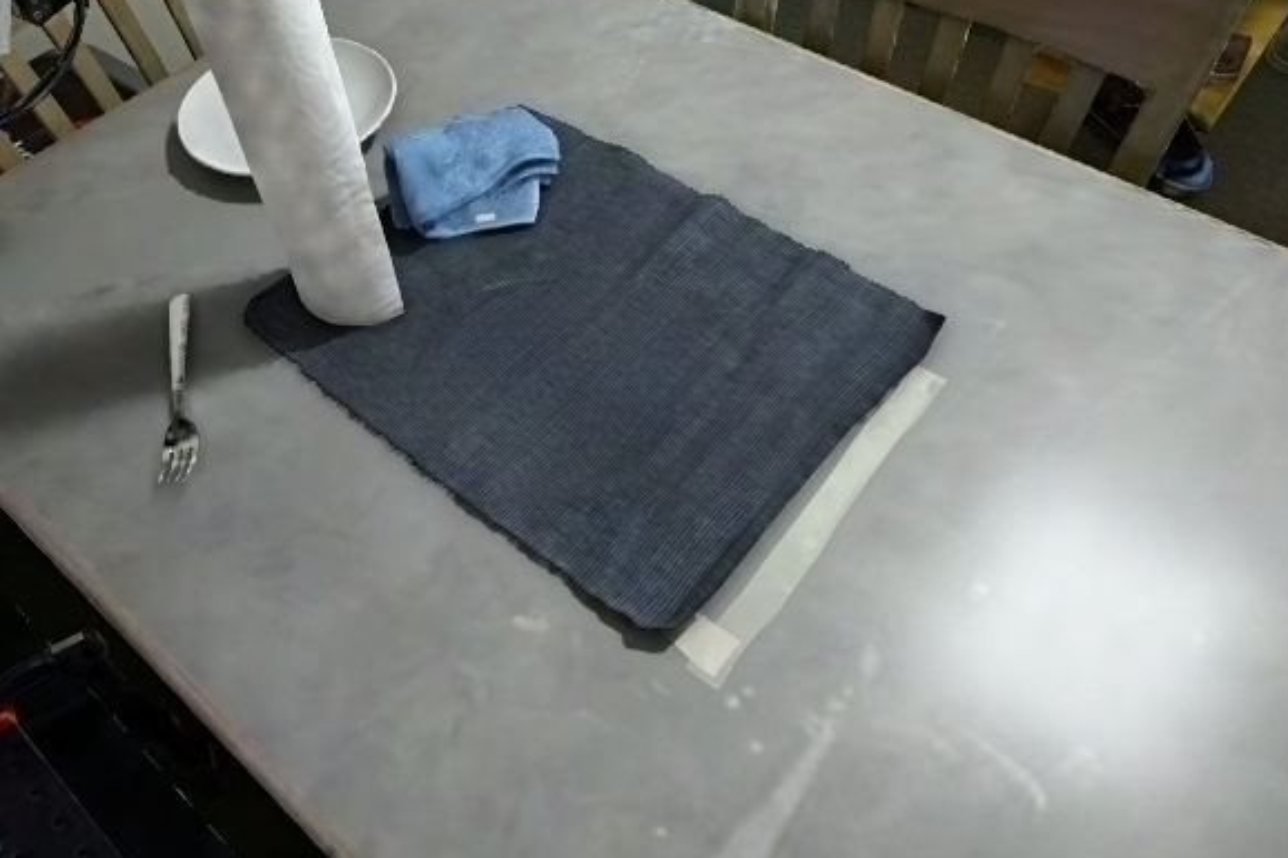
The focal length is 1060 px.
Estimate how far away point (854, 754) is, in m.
0.588
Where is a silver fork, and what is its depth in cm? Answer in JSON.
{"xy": [179, 442], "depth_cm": 75.2}
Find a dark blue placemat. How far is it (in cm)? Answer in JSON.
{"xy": [749, 355], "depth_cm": 75.9}
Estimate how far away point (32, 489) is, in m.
0.738
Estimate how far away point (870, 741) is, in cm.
59.2
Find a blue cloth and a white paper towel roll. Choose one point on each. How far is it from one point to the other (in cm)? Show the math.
Blue cloth: at (464, 170), depth: about 86.4 cm
White paper towel roll: at (279, 27), depth: about 61.7 cm
Offset across the image: about 8.8 cm
Depth offset = 86.4 - 61.7 = 24.7 cm
Straight-line distance = sqrt(offset across the image^2 + depth offset^2) = sqrt(8.8^2 + 24.7^2) = 26.2 cm
